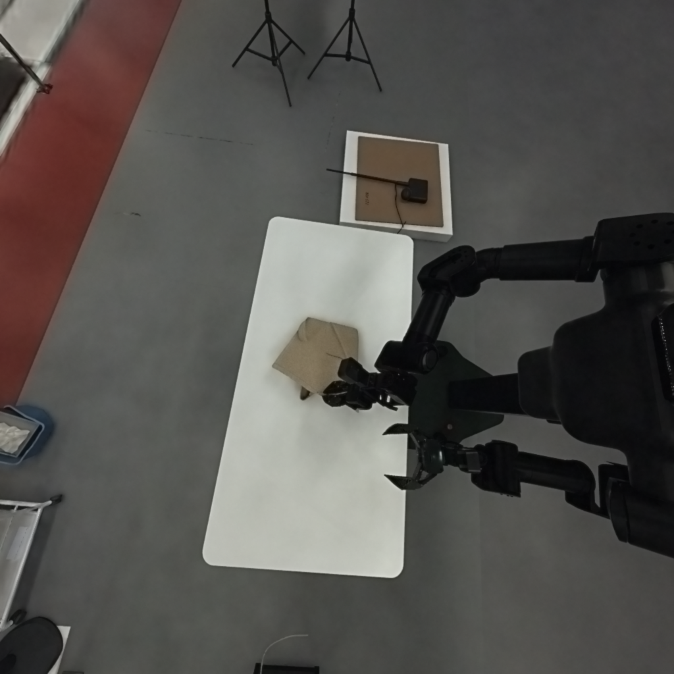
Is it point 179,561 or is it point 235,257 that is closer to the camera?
point 179,561

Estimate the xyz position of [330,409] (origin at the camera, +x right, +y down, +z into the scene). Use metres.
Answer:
(-0.021, 0.248, 0.844)

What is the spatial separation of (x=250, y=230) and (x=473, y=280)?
1.732 metres

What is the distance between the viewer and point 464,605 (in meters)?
1.401

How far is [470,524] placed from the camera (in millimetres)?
1501

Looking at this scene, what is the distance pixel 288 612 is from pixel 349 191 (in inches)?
105.90

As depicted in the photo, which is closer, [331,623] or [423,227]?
[331,623]

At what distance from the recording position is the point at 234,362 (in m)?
1.632

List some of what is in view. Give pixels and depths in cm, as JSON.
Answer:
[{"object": "black box", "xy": [420, 193], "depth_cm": 187.0}, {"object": "brown rectangular board", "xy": [369, 209], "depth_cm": 186.3}, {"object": "white box", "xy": [414, 233], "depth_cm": 189.0}, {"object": "crumpled white paper", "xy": [12, 435], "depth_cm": 137.3}, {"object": "blue bin", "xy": [46, 420], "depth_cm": 145.1}]

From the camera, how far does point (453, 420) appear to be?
1.334 meters

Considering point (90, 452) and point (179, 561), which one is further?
point (90, 452)

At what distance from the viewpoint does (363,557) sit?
0.748 m

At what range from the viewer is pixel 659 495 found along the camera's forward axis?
14.29 inches

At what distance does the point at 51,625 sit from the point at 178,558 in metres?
0.627

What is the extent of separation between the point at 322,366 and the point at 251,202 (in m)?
1.717

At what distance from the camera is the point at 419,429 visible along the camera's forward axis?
668 millimetres

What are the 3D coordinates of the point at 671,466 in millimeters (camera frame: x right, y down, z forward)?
(484, 189, 358)

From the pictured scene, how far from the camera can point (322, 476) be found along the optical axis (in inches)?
31.19
